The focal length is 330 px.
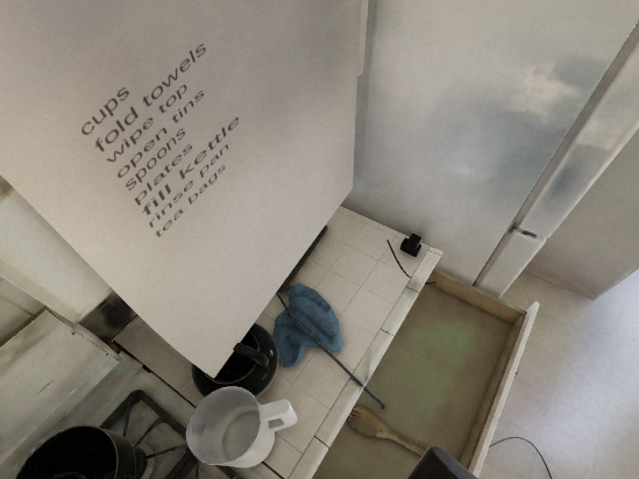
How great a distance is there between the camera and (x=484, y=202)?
84.4 centimetres

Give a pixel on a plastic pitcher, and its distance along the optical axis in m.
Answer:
(234, 424), 0.741 m

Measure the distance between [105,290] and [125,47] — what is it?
28.4 centimetres

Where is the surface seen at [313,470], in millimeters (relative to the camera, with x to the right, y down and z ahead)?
(-12, 500, 675)

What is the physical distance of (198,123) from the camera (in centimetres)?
44.2

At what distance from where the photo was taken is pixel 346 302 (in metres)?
0.930

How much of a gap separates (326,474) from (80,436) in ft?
1.874

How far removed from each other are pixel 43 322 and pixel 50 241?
16.50 inches

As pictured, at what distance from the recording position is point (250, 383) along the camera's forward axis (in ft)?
2.365

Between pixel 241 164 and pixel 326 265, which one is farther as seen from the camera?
pixel 326 265

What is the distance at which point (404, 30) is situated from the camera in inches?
27.57

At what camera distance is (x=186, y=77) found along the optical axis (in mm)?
406

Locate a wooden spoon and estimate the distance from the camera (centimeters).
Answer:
(362, 419), 88.5 centimeters

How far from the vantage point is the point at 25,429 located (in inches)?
24.74

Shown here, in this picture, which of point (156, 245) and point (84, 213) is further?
point (156, 245)

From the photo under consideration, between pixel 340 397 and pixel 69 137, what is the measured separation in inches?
27.98

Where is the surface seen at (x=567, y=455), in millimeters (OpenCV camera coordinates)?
(1140, 996, 1417)

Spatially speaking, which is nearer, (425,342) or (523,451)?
(425,342)

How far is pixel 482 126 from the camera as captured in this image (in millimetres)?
727
